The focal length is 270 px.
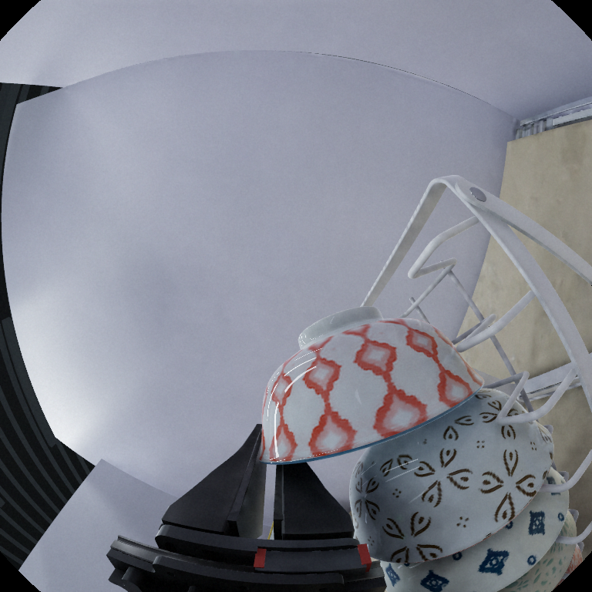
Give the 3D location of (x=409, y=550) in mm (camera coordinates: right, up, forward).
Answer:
(44, -98, 64)

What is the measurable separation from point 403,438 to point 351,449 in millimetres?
46

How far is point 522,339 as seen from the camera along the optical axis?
229mm

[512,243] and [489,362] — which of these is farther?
[489,362]

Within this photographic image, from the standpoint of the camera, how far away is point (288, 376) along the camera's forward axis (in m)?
0.102

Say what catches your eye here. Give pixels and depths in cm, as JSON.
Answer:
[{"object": "patterned bowl", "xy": [358, 394], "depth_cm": 8.2}, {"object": "white wire dish rack", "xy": [479, 199], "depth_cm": 8.5}]

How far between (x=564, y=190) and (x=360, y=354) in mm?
313

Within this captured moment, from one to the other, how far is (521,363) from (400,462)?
247mm

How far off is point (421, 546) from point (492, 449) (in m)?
0.046

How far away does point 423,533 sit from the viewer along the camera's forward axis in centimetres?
6.4

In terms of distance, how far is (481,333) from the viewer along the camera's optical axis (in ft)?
0.252

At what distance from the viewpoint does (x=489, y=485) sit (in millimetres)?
62

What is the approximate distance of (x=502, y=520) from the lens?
5.1 cm

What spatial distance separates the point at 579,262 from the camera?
0.257 feet

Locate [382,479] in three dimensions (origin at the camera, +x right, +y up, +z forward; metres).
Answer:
(0.036, -0.076, 0.090)

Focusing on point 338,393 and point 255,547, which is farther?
point 338,393

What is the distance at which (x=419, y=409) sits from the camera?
73 millimetres
